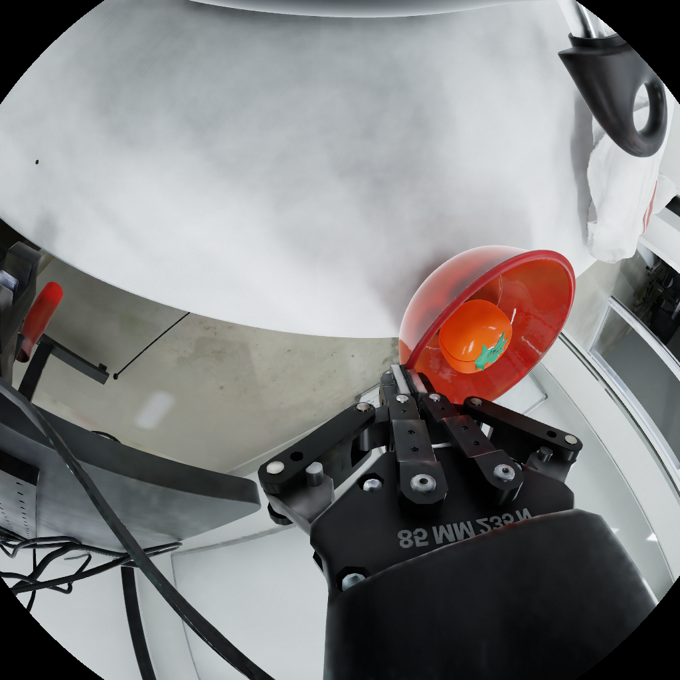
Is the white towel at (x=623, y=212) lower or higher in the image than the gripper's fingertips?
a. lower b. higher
b
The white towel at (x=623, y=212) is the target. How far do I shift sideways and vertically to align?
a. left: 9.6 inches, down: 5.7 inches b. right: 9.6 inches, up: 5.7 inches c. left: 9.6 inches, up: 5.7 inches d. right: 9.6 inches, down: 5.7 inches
b
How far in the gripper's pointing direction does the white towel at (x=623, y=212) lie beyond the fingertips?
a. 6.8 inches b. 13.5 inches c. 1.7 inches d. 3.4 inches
c
